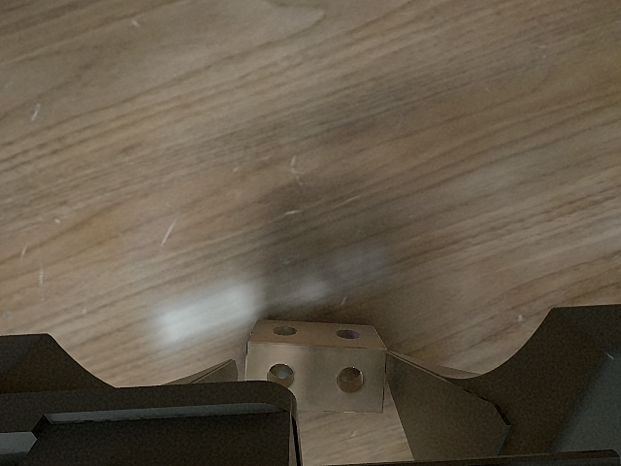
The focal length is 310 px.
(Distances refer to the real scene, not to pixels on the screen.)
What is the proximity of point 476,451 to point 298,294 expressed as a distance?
10.2cm

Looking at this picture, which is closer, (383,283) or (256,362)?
(256,362)

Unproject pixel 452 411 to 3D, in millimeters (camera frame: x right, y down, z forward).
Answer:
(39, 49, 86)

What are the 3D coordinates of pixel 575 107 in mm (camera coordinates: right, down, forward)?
(137, -65, 162)

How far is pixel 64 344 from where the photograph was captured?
16.4cm

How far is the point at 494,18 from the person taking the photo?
0.16 metres

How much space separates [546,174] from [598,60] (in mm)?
63

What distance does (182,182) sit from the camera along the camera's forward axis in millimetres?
161

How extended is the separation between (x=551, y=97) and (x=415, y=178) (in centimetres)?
8.1

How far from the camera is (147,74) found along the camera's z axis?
0.16m

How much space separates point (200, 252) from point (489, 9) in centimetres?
19.2

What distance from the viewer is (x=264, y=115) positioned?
160 mm

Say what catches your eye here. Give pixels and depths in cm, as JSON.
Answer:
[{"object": "wooden block", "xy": [291, 358], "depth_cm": 13.5}]

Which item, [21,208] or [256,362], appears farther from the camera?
[21,208]

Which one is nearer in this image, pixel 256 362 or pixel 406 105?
pixel 256 362

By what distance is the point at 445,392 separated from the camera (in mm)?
90

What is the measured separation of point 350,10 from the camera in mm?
158

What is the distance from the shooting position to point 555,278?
16.6 centimetres
